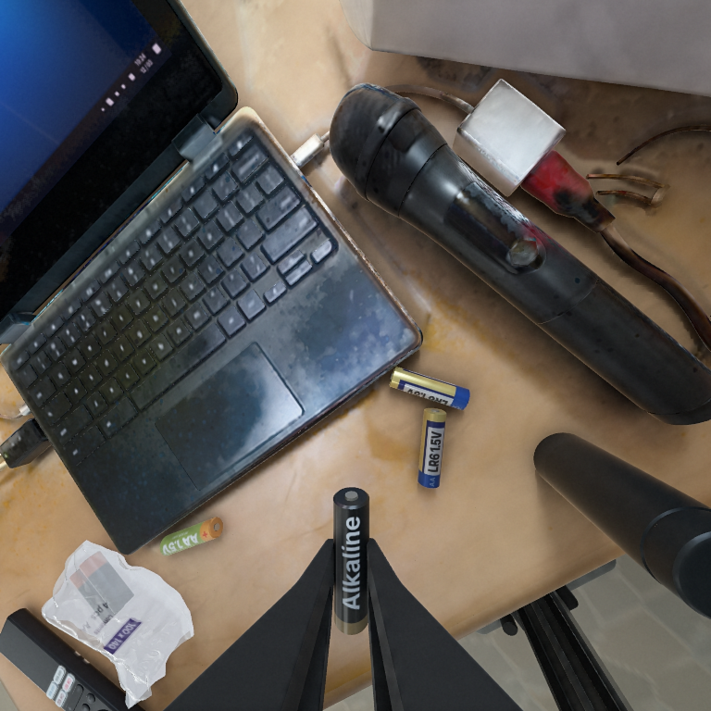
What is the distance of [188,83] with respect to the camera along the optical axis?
16.0 cm

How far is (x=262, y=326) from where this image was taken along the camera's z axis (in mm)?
182

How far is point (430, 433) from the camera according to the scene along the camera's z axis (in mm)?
167

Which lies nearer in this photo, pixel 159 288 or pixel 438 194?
pixel 438 194

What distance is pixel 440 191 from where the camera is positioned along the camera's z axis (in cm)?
13.3

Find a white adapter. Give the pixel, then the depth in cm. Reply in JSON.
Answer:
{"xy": [514, 130], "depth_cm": 14.7}

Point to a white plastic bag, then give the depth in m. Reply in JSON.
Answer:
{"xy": [128, 616], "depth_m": 0.208}

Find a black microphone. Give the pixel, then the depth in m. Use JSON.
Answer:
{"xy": [455, 200], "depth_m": 0.133}

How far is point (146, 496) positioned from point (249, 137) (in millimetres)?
278

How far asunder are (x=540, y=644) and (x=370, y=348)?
0.788 m

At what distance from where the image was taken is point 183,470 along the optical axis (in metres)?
0.198

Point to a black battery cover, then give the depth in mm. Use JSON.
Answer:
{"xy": [663, 520], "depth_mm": 93}

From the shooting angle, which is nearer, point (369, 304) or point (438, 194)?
point (438, 194)

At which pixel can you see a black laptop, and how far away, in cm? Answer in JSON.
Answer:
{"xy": [156, 357], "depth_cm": 19.7}

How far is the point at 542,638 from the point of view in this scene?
0.549 meters

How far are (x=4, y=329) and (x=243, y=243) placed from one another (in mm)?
215

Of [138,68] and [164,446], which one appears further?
[164,446]

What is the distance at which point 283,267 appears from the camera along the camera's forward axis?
6.96 inches

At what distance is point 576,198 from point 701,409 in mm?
125

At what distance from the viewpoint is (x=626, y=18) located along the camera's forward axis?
0.385 feet

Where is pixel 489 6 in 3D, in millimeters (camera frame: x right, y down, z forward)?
(65, -171, 127)

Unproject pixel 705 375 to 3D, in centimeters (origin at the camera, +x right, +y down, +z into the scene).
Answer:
(17.0, 1.0, 12.6)
